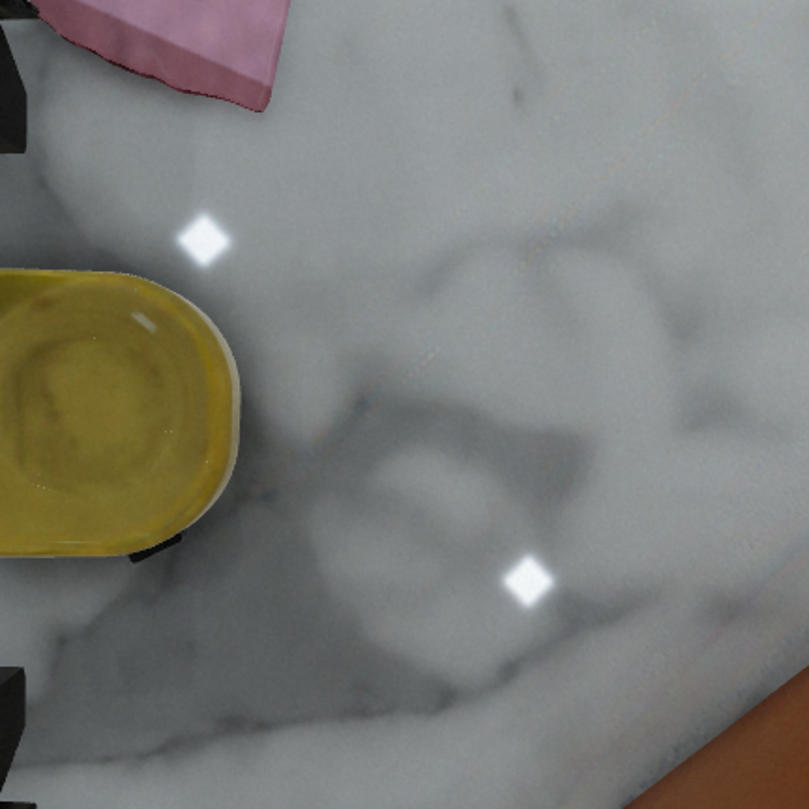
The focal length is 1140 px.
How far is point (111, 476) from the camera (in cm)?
20.3
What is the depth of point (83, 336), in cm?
20.1
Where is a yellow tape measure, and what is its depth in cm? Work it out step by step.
Pixel: (73, 384)
Edges: (76, 556), (85, 271)
Span in the image = sqrt((85 - 76)^2 + (556 - 271)^2) = 285 px
Real span: about 5.0 cm
Distance = focal length * real span / span in the image = 1140 * 5.0 / 285 = 20.0 cm
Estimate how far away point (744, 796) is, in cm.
20.3
